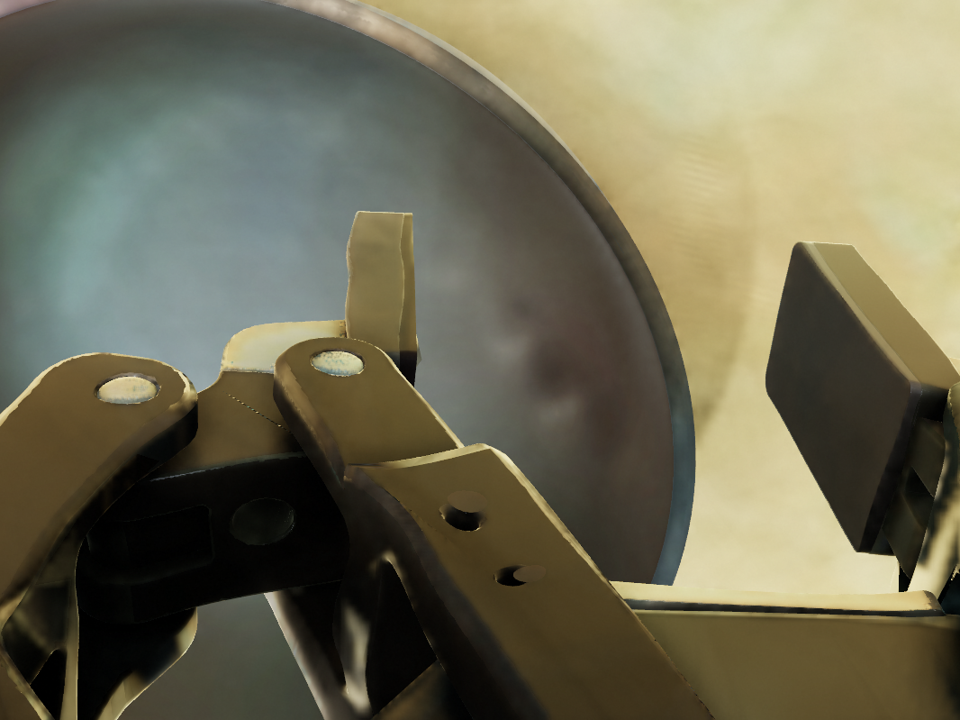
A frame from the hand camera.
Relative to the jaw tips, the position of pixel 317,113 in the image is higher.
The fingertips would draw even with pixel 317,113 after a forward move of 105 mm.
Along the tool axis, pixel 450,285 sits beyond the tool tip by 100 mm.
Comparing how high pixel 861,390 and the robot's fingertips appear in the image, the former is lower.
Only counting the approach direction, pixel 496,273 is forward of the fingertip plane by 96 mm.
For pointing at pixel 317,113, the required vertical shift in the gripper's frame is down.
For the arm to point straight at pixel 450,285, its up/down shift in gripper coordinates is 47 mm down.
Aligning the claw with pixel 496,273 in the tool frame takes 2 mm left and 42 mm down.
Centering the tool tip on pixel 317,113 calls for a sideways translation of 38 mm left.
